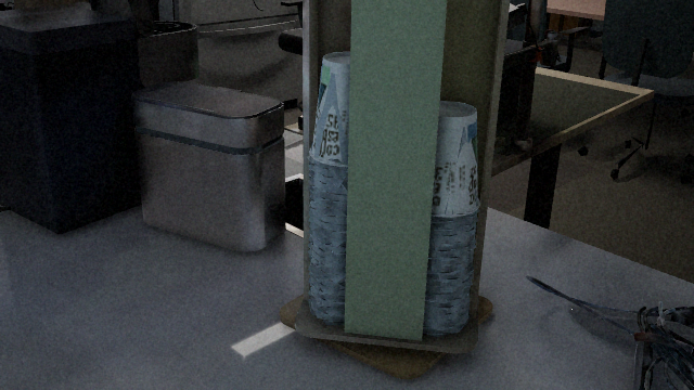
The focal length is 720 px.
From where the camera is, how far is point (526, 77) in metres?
1.855

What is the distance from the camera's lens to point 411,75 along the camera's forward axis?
0.733 meters

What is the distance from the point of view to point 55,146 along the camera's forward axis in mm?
1107

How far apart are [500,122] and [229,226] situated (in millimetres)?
1231

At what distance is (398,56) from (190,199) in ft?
1.717

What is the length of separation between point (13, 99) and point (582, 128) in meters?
1.606

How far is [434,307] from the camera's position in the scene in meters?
0.847

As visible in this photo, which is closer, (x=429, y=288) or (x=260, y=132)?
(x=429, y=288)

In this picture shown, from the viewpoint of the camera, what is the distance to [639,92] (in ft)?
8.133

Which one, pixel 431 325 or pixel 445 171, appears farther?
pixel 431 325

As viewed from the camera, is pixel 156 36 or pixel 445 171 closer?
pixel 445 171

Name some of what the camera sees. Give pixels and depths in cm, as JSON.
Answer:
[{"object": "bin", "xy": [230, 178], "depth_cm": 107.4}, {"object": "cup", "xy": [331, 142], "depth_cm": 79.1}]

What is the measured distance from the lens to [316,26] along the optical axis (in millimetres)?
826

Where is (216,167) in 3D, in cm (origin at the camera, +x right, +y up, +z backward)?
(-19.7, 4.2, -108.0)

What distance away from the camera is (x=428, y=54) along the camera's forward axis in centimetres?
72.2

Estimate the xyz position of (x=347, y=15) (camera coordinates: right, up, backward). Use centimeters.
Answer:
(0.1, 20.6, -82.3)

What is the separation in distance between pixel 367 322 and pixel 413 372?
0.261 feet

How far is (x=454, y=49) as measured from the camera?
0.819 metres
